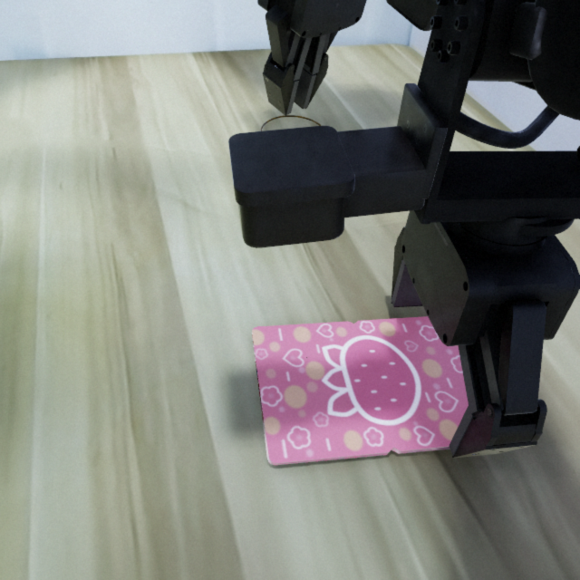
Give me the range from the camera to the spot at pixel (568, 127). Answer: 20.9 inches
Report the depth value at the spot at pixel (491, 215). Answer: 9.4 inches
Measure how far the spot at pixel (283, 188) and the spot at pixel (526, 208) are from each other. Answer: 4.2 inches
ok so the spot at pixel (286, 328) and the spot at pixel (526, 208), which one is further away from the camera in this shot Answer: the spot at pixel (286, 328)
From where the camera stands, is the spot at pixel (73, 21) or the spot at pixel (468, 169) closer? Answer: the spot at pixel (468, 169)
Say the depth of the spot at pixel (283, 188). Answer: 8.3 inches
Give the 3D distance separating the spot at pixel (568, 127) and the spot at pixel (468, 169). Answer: 13.8 inches
